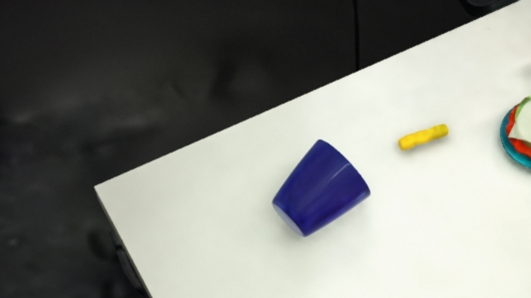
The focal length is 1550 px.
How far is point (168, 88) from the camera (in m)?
2.655
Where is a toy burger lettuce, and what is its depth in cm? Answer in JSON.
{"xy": [521, 105], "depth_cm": 163.3}
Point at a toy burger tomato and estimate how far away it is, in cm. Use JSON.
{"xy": [517, 145], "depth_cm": 162.5}
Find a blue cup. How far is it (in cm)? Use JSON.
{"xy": [307, 210], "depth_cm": 154.7}
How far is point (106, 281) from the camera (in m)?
2.443
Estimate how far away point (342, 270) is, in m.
1.566
